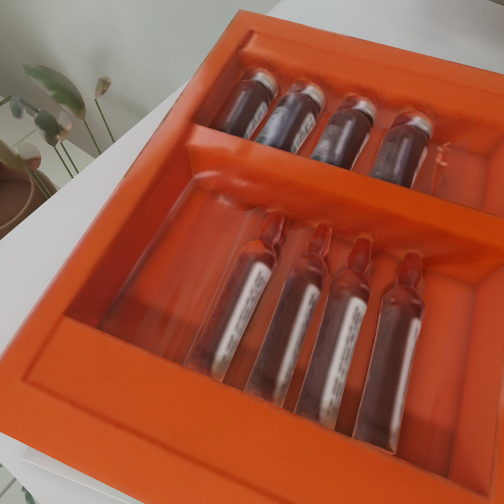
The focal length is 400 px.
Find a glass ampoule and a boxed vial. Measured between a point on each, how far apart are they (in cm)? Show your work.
Glass ampoule: at (265, 386), depth ≈ 14.4 cm
Boxed vial: at (344, 152), depth ≈ 19.0 cm
Gap across the image ≈ 10.2 cm
Depth gap = 19.0 - 14.4 = 4.6 cm
Total distance = √(gap across the image² + depth gap²) = √(10.2² + 4.6²) = 11.2 cm
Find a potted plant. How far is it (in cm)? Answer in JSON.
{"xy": [63, 84], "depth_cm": 58.4}
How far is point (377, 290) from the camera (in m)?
0.179
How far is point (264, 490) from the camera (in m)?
0.117
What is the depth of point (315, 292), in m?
0.163
